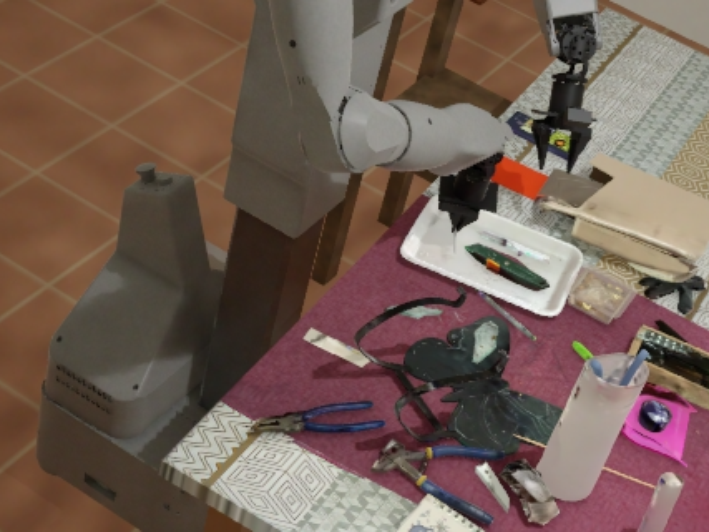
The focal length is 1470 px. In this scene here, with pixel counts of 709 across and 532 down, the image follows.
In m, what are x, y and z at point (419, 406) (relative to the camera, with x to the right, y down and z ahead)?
(0.100, 0.218, 2.282)

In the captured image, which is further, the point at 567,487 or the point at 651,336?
the point at 651,336

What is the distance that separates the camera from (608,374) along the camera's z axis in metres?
2.146

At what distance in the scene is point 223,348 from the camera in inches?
108.42

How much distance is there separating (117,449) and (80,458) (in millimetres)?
114

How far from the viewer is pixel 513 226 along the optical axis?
267.1 cm

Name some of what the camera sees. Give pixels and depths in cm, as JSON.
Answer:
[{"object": "beige bag", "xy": [661, 236], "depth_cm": 267.3}, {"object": "clear plastic container", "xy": [601, 316], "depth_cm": 254.4}, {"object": "blue handled pliers", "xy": [391, 459], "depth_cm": 218.9}, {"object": "wooden box", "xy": [708, 401], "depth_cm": 242.5}]

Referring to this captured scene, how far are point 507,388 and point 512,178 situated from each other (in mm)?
583

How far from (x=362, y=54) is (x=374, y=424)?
58.8 cm

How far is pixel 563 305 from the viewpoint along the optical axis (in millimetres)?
2537

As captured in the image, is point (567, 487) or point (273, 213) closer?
point (567, 487)

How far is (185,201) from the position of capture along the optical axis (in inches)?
106.97

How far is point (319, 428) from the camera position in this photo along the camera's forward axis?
2.207 m

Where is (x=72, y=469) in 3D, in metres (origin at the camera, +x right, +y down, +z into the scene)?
(-0.548, 0.395, 2.866)

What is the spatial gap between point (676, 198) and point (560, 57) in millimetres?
412

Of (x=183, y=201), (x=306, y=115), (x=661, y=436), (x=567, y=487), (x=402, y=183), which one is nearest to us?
(x=306, y=115)

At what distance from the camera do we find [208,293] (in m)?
2.827

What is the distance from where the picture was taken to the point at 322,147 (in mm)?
2025
